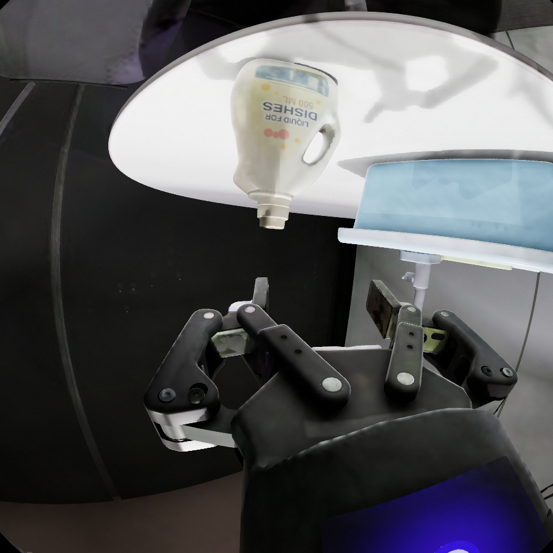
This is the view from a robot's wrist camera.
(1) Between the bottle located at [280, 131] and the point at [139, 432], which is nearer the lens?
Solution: Pretty sure it's the bottle located at [280, 131].
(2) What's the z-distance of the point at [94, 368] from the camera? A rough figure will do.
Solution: About 0.86 m.
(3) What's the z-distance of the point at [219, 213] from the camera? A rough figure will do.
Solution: 1.09 m from the camera.
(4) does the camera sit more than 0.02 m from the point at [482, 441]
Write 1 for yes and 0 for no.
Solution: 1
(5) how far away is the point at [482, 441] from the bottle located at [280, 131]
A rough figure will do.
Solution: 0.13 m
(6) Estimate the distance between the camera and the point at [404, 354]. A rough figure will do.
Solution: The point at [404, 354] sits about 0.08 m away.
